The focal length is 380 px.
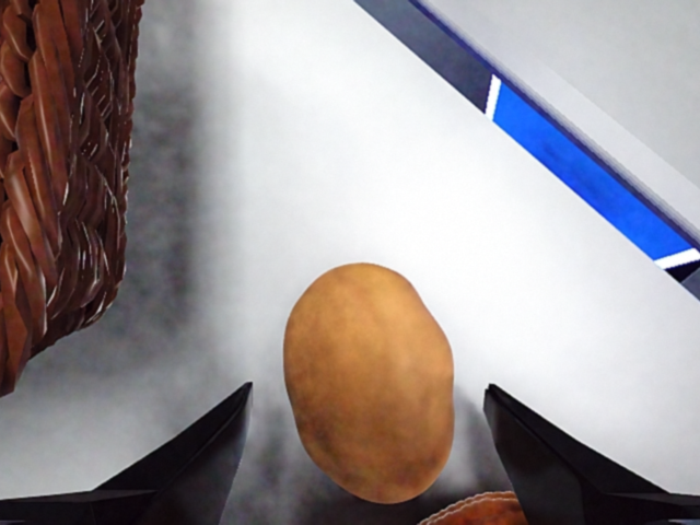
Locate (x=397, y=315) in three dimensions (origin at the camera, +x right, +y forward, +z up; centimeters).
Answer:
(1.6, 12.7, -1.8)

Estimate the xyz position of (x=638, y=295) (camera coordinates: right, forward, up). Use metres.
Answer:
(0.126, 0.167, -0.015)

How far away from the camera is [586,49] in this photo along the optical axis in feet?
0.69

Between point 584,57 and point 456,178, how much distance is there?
104 mm

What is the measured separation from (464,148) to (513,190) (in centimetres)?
3.3

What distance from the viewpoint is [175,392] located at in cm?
20.0

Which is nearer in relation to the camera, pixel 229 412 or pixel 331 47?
pixel 229 412

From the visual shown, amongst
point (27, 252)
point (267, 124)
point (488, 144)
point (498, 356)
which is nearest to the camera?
point (27, 252)

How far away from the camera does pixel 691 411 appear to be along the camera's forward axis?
0.15 meters

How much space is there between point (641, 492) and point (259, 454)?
0.15m

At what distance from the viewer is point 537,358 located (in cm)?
17.0

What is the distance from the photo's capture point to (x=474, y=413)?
0.17 meters

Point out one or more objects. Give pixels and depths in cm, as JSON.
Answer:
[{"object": "brown potato", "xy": [386, 363], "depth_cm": 11.9}]

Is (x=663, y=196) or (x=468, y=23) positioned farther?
(x=468, y=23)

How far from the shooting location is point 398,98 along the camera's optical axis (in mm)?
211

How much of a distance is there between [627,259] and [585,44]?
12.7 cm

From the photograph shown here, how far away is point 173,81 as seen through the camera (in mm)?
245

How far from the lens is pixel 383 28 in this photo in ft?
0.73
